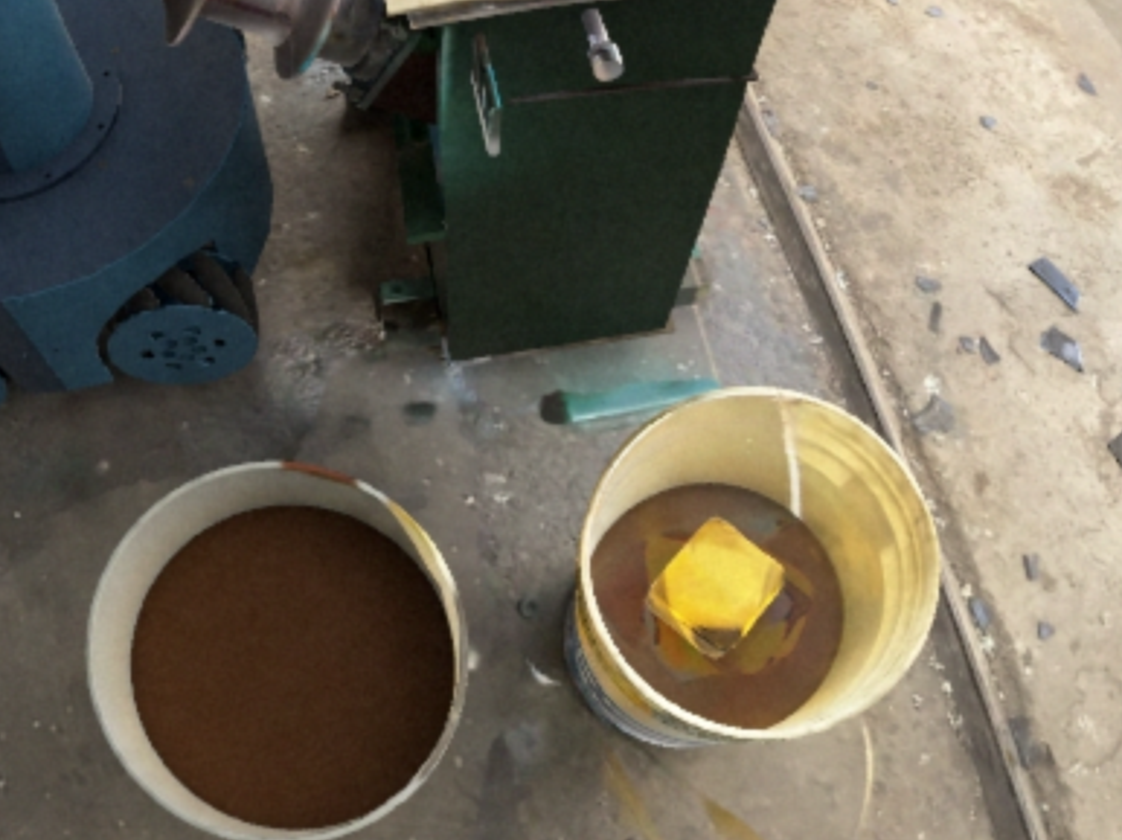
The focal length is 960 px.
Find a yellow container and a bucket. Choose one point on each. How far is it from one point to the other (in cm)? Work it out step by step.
Yellow container: at (696, 591), depth ≈ 86.5 cm
Bucket: at (254, 713), depth ≈ 70.0 cm
Difference across the image ≈ 37.7 cm
Depth difference = 86.5 - 70.0 = 16.5 cm
Distance = √(difference across the image² + depth difference²) = √(37.7² + 16.5²) = 41.2 cm
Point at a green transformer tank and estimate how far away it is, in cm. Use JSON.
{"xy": [507, 202], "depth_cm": 88.9}
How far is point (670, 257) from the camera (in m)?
1.06
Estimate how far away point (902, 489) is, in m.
0.81
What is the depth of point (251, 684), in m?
0.71
